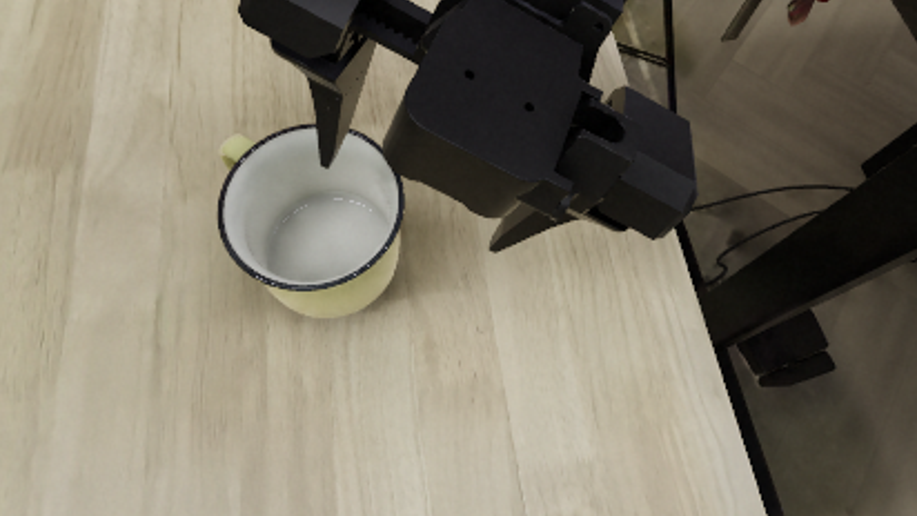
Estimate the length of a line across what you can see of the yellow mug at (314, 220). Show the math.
Physical size ≈ 9.4 cm
Opposite edges: (218, 220), (402, 220)
Size in the image = 402 - 218 = 184 px
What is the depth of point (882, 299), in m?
1.183
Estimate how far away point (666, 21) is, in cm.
111.4
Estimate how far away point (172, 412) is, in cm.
35.5
